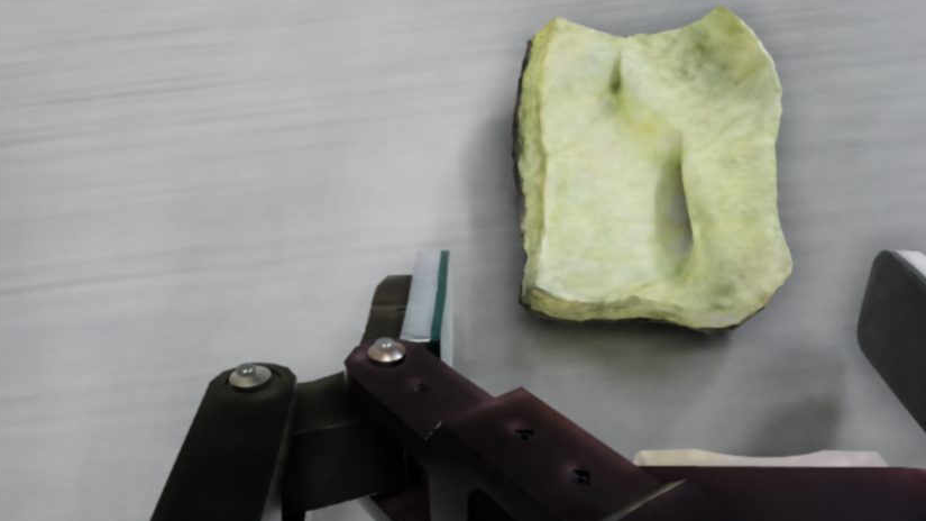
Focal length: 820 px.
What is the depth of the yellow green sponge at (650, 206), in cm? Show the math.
Real size ≈ 6.1 cm
Edge pixels: (643, 33), (656, 322)
Apparent size = sqrt((656 - 643)^2 + (322 - 33)^2) = 289 px
Depth = focal length * real size / apparent size = 820 * 6.1 / 289 = 17.3 cm
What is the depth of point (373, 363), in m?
0.114
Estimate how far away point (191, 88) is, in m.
0.192
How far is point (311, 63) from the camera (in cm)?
19.2
